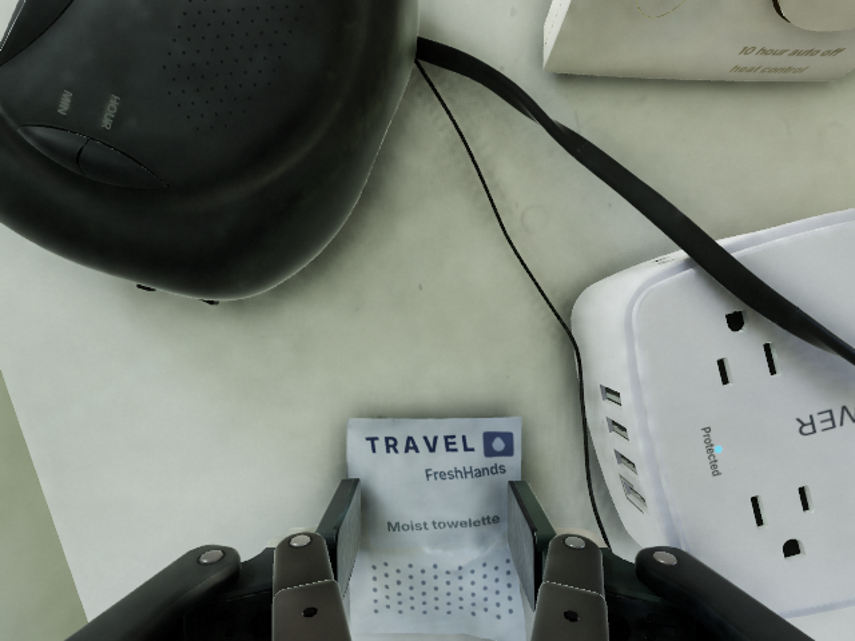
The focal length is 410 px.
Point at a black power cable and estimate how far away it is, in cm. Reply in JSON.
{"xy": [676, 221], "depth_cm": 10.3}
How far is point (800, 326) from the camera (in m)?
0.097
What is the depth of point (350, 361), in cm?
14.7
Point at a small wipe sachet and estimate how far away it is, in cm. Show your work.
Location: (424, 489)
Endpoints: (432, 419), (438, 634)
Apparent size = √((438 − 432)² + (634 − 419)²) = 215 px
Real size ≈ 7.5 cm
Distance = focal length × real size ÷ apparent size = 410 × 7.5 ÷ 215 = 14.3 cm
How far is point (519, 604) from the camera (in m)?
0.141
